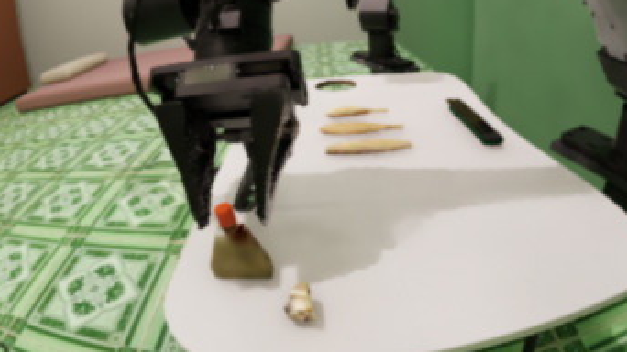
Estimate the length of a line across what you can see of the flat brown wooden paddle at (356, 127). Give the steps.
True span ≈ 9.8 cm
Opposite edges: (319, 130), (395, 124)
Apparent span = √((395 - 319)² + (130 - 124)²) = 76 px
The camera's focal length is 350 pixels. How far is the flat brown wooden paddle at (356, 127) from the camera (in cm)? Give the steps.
Distance from the camera = focal length · true span / apparent span = 350 · 9.8 / 76 = 45.1 cm
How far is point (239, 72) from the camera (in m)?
0.20
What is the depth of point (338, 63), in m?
2.00
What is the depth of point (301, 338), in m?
0.18
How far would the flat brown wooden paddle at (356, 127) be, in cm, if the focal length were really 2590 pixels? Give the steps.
Distance from the camera = focal length · true span / apparent span = 2590 · 9.8 / 76 = 334.0 cm
